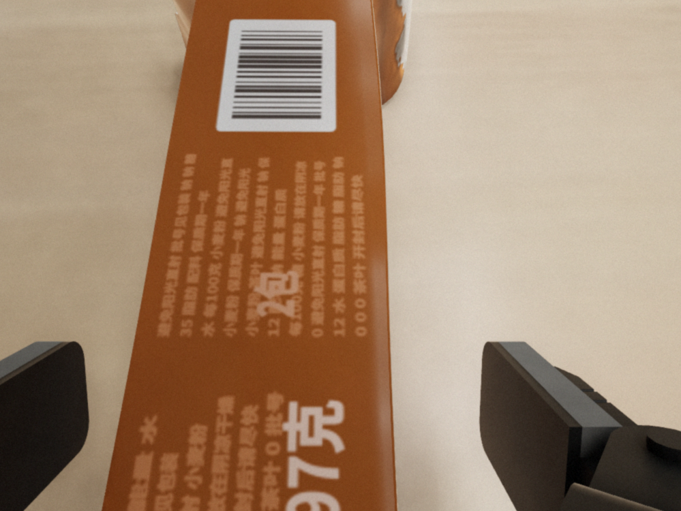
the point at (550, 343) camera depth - 15.3 centimeters.
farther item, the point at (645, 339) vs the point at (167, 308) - The point at (645, 339).
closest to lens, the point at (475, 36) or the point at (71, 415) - The point at (71, 415).
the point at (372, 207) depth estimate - 11.2 centimeters.
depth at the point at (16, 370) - 8.1 centimeters.
